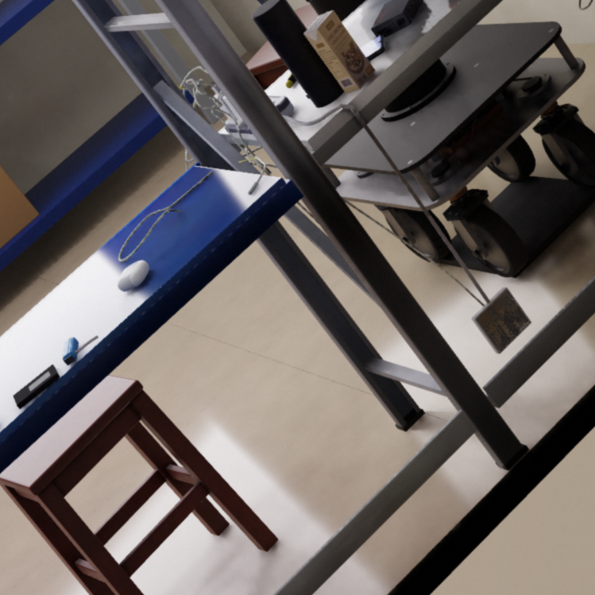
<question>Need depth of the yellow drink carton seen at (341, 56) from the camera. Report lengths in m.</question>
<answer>3.04</answer>
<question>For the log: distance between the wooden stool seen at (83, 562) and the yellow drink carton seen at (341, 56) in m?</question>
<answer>1.15</answer>
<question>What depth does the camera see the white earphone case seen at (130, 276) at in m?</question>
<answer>2.98</answer>
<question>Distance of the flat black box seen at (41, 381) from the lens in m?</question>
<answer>2.88</answer>
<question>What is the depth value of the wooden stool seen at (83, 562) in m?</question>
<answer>3.52</answer>
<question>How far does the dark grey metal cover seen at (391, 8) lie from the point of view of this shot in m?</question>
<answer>3.23</answer>
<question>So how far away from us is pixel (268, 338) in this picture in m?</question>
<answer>4.38</answer>
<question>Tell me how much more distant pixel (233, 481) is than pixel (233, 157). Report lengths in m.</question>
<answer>0.62</answer>
